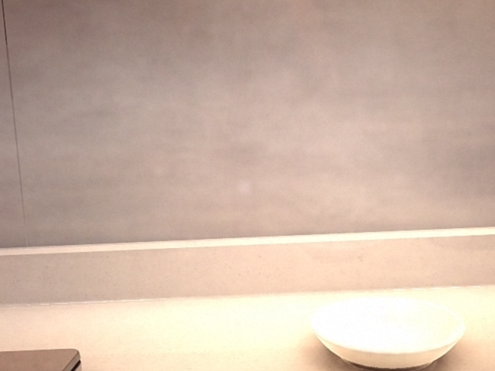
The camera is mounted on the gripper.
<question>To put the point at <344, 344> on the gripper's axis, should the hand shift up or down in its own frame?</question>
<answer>down</answer>
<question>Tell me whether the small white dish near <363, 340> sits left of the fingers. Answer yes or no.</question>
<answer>no</answer>
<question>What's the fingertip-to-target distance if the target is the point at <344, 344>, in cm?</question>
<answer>26.1</answer>
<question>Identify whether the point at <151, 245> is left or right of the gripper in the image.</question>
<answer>left</answer>
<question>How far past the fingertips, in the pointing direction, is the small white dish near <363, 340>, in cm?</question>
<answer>28.5</answer>
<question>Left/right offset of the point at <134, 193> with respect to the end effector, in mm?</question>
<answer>left by 123</answer>
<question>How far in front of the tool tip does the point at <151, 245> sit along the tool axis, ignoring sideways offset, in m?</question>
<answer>0.417</answer>
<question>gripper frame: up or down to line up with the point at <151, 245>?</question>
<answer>down</answer>
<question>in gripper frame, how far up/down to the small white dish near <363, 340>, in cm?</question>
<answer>down by 10.7</answer>
